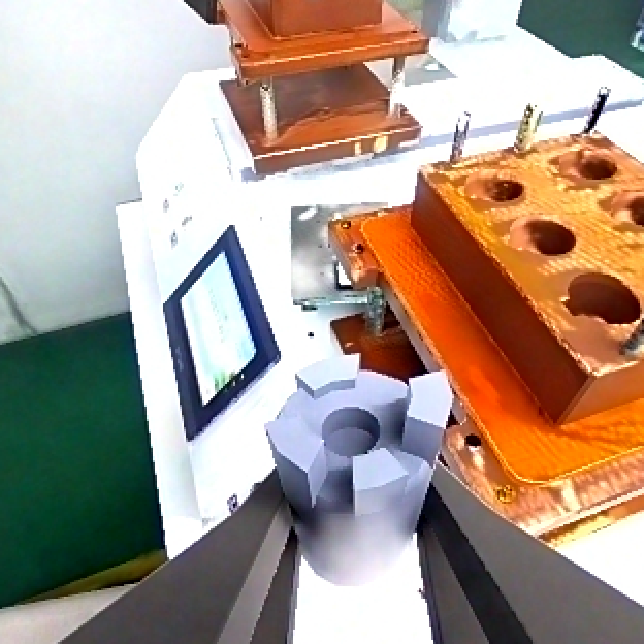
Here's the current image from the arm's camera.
In this image, the depth of the orange fixture near column 325, row 46 is roughly 48.6 centimetres.
In this image, the depth of the touch screen near column 230, row 358 is roughly 46.7 centimetres.
In this image, the depth of the surface at column 605, row 238 is roughly 21.5 centimetres.
In this image, the depth of the surface at column 422, row 556 is roughly 9.8 centimetres.
In this image, the depth of the surface at column 331, row 31 is roughly 50.0 centimetres.
In this image, the depth of the surface at column 366, row 401 is roughly 8.5 centimetres.
A string stretched from the orange fixture near column 325, row 46 to the surface at column 331, row 31 would measure 2.6 centimetres.
